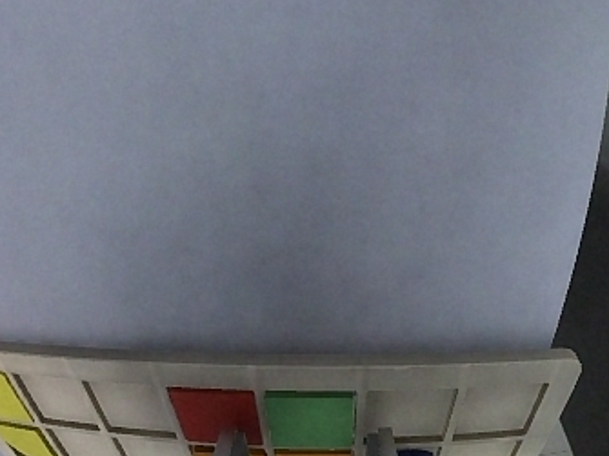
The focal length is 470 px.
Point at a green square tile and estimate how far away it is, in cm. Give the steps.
Position in the image: (335, 407)
Edge pixels: (267, 419), (352, 419)
Apparent span = 352 - 267 = 85 px
Real span: about 2.5 cm
Distance from the camera = focal length * real span / apparent span = 470 * 2.5 / 85 = 13.8 cm
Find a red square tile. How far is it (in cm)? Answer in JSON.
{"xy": [191, 409], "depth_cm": 13.3}
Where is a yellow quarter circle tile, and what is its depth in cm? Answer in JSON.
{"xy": [22, 440], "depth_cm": 14.9}
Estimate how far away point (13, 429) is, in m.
0.14
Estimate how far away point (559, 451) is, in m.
1.46
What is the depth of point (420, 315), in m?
0.12
